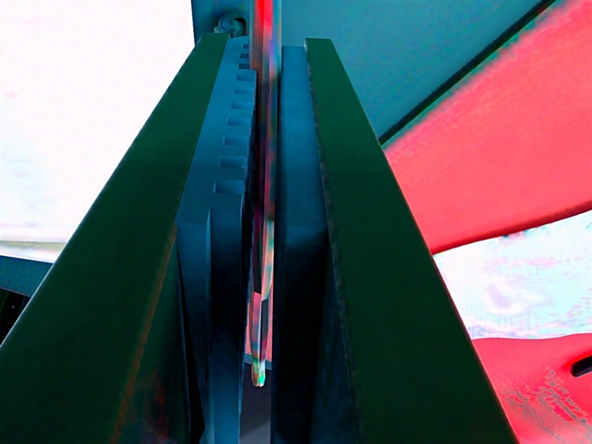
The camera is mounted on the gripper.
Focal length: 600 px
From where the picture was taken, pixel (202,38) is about 7.4 cm away.
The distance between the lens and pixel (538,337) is 33.2 cm.
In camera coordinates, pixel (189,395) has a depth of 4.6 cm.
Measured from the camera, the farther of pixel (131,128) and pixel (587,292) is pixel (587,292).
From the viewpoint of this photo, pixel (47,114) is 20.9 cm away.
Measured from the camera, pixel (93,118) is 21.1 cm away.
